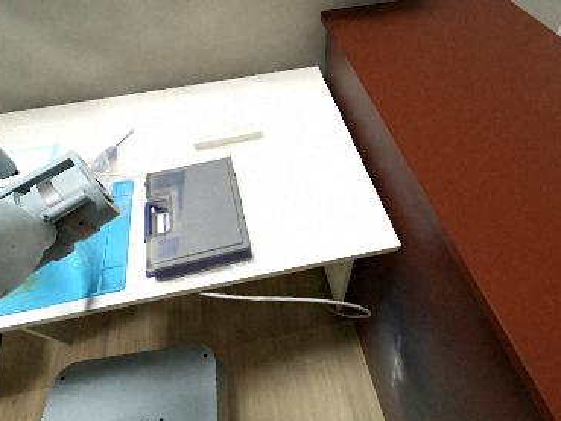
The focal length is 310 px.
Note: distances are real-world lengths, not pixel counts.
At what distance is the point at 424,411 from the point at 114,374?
883 millimetres

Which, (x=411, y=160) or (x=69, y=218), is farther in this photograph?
(x=411, y=160)

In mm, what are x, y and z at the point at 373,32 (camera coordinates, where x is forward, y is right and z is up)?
(854, 251, 451)

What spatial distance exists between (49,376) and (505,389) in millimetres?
1589

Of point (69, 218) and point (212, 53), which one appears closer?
point (69, 218)

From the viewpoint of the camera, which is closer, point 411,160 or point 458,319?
point 458,319

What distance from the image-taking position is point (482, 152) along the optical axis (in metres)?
0.554

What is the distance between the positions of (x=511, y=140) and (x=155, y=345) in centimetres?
139.8

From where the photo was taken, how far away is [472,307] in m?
0.444

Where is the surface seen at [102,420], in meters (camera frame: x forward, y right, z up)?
(0.839, -0.497, -0.604)

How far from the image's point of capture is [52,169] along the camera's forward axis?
35.2 centimetres

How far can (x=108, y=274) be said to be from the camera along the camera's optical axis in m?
0.626

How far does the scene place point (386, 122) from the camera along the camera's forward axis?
0.627 metres

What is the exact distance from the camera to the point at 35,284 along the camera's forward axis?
0.625 meters

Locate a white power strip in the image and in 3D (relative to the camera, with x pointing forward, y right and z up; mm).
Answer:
(254, 126), at (841, -60, 205)

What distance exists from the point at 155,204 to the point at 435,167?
0.564 meters

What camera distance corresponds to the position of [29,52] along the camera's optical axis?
0.922 metres

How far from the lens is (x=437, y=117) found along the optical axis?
2.047 ft
